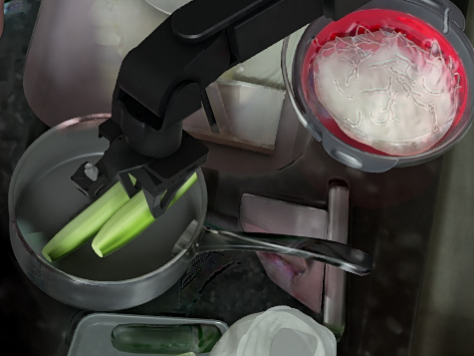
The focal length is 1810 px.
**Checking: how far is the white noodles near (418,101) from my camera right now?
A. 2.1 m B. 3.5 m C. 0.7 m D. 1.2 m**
A. 2.1 m

